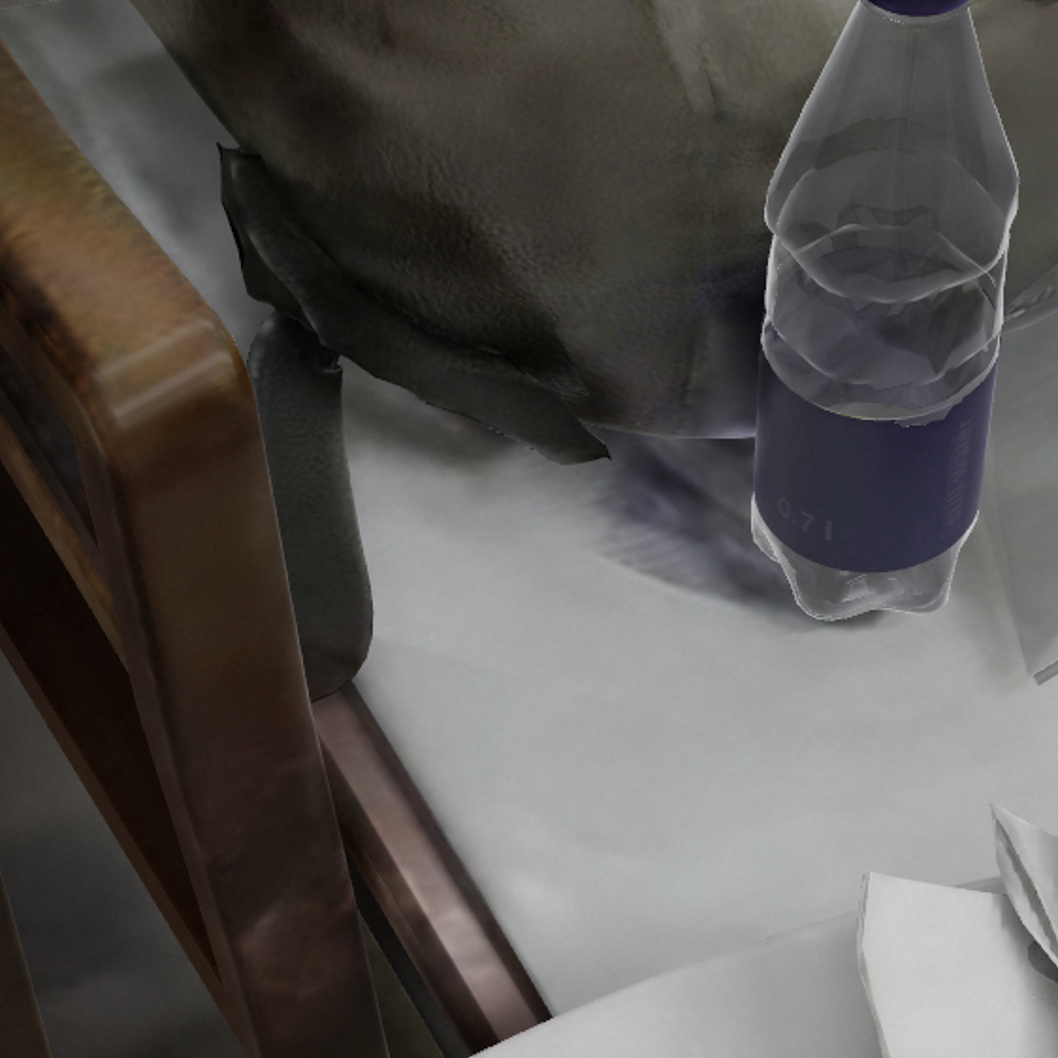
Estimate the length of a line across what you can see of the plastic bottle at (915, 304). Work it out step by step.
Real size ≈ 6.0 cm
Opposite edges: (766, 296), (1003, 310)
Size in the image = sqrt((1003 - 766)^2 + (310 - 296)^2) = 237 px
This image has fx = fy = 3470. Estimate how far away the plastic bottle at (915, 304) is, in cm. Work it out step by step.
Depth = focal length * real size / size in the image = 3470 * 6.0 / 237 = 87.8 cm
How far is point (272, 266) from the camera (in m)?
1.002
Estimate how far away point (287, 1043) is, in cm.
96.5
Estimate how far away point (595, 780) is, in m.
0.944
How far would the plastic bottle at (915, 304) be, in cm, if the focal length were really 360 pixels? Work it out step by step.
Depth = focal length * real size / size in the image = 360 * 6.0 / 237 = 9.1 cm
